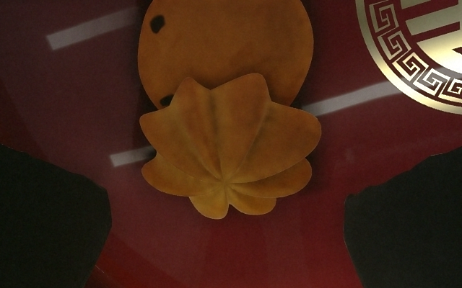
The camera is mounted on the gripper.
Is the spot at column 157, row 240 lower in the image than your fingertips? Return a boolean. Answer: true
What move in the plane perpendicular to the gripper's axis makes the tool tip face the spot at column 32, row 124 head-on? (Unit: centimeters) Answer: left: 5.4 centimeters, up: 0.7 centimeters
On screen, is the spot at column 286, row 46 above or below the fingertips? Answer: above
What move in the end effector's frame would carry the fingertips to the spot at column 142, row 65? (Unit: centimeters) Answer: left: 1.9 centimeters, up: 2.4 centimeters, forward: 1.4 centimeters
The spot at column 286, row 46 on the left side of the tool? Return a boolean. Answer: false
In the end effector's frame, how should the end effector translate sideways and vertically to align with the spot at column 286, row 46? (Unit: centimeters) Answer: right: 1.4 centimeters, up: 2.9 centimeters
